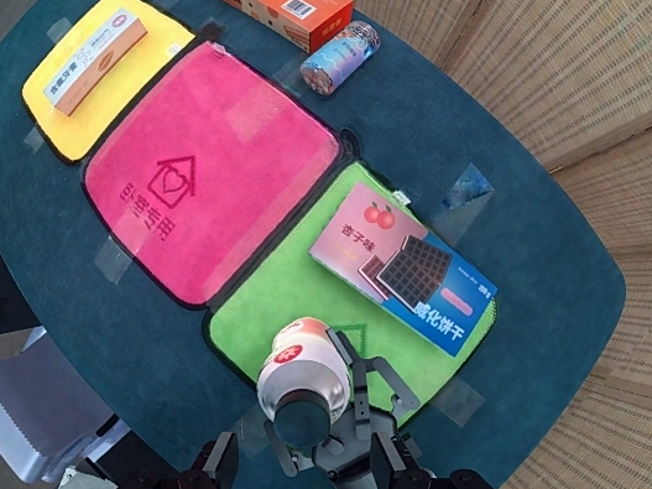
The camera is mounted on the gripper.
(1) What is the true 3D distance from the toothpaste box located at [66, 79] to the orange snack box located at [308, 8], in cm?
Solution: 38.4 cm.
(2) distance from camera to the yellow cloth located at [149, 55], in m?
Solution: 0.394 m.
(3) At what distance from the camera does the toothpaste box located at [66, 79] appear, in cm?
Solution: 34.2 cm.
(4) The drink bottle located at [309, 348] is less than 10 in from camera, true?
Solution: Yes.
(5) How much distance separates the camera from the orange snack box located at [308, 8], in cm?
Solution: 36.0 cm.
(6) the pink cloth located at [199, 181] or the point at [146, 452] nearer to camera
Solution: The pink cloth located at [199, 181].
